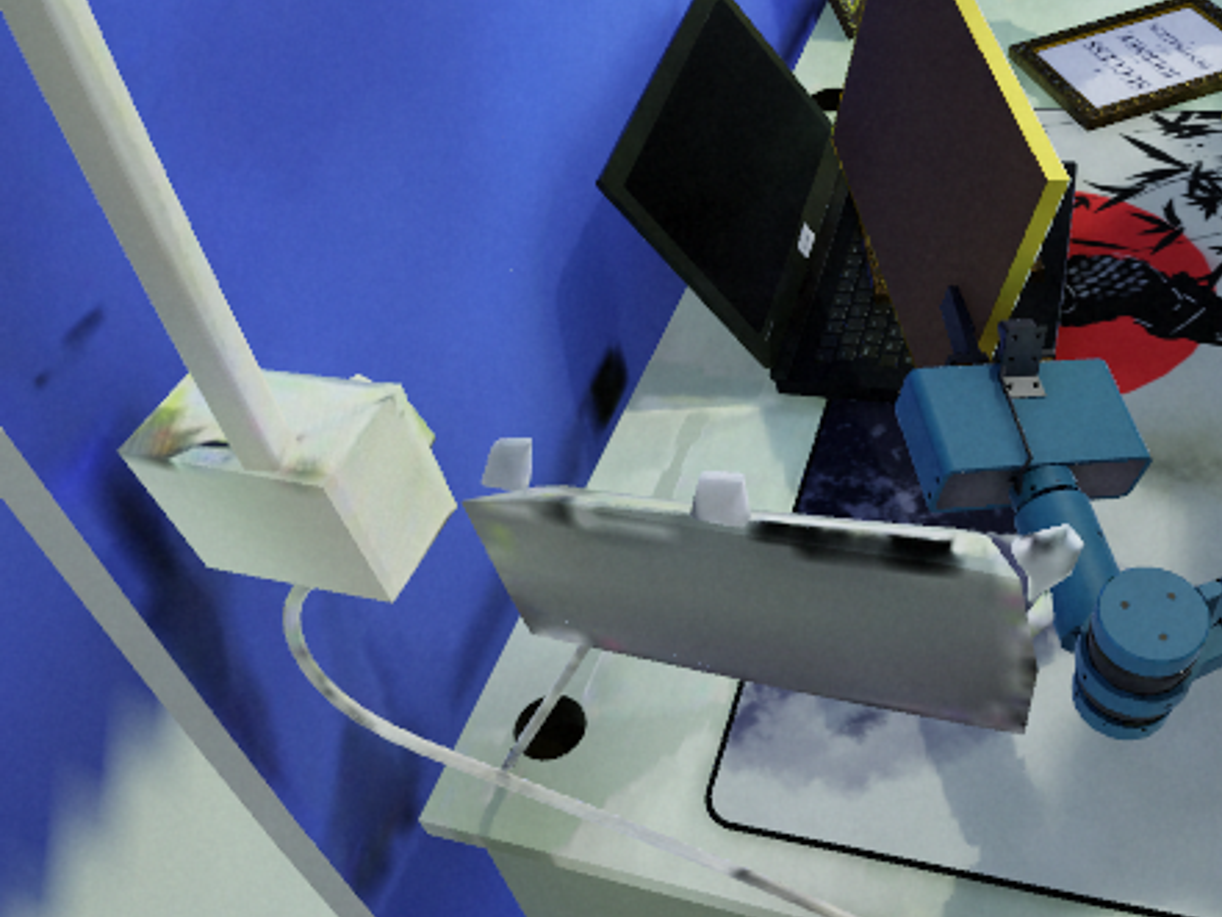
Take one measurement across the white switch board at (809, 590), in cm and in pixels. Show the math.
Actual span ~ 23.4 cm
Endpoints: (479, 535), (1041, 629)
Span in the image = sqrt((1041 - 479)**2 + (629 - 535)**2) = 570 px
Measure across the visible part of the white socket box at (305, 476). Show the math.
Actual span ~ 15.6 cm
Endpoints: (125, 441), (456, 506)
Span in the image = sqrt((456 - 125)**2 + (506 - 441)**2) = 337 px
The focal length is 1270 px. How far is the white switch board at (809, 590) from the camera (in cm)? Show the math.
Depth = focal length * actual span / span in the image = 1270 * 23.4 / 570 = 52.1 cm
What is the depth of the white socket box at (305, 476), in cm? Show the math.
Depth = focal length * actual span / span in the image = 1270 * 15.6 / 337 = 58.8 cm
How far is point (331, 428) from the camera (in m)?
0.58
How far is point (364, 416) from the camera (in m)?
0.58
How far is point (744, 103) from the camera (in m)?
1.20
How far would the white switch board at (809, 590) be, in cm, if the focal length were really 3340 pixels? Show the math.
Depth = focal length * actual span / span in the image = 3340 * 23.4 / 570 = 137.1 cm
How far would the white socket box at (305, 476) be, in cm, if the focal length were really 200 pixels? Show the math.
Depth = focal length * actual span / span in the image = 200 * 15.6 / 337 = 9.3 cm
